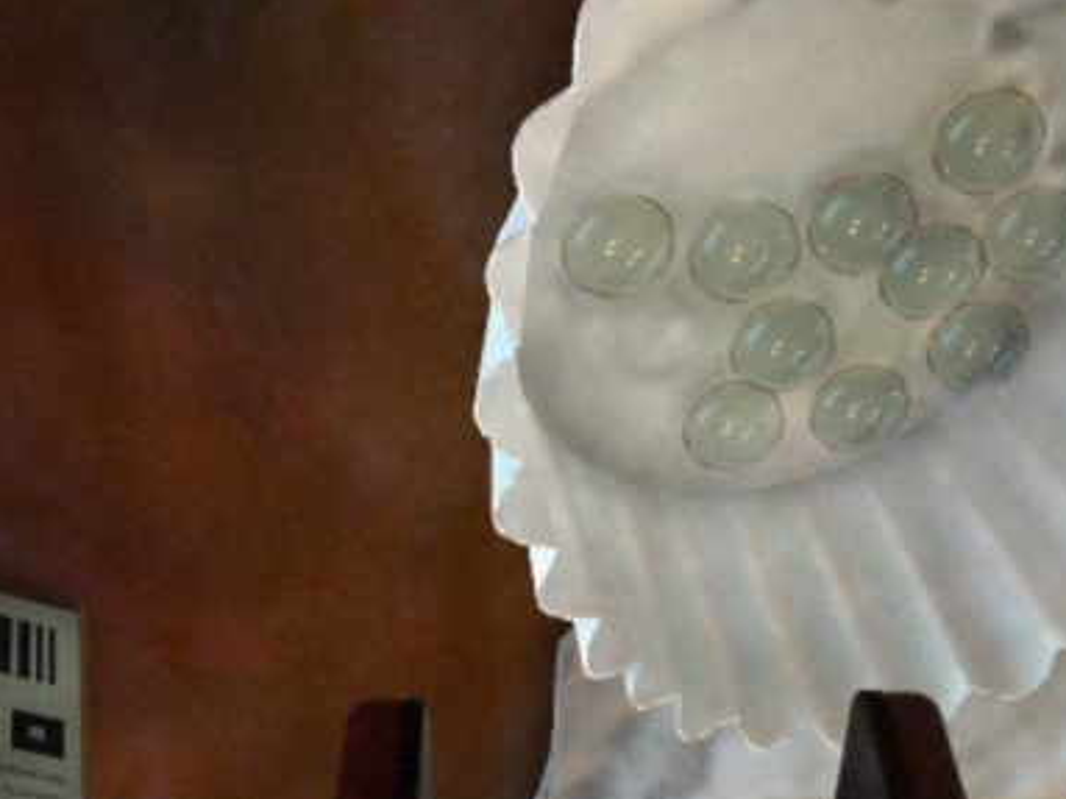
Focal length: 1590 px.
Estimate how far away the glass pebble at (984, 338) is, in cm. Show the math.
Real span ≈ 1.7 cm
Opposite edges: (940, 382), (1014, 309)
Apparent span = √((1014 - 940)² + (382 - 309)²) = 104 px
Depth = focal length · real span / apparent span = 1590 · 1.7 / 104 = 26.0 cm
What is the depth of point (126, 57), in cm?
21.6
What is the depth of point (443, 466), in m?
0.276
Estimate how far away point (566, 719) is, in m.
0.319
